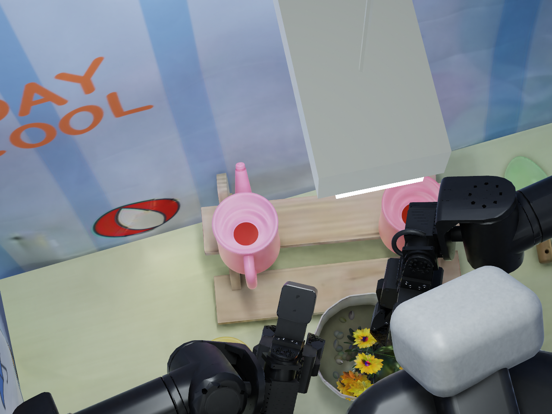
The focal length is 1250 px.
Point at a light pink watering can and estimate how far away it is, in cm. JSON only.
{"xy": [235, 220], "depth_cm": 186.4}
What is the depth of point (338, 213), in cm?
198.1
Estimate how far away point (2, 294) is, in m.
2.098
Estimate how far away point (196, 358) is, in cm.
158.1
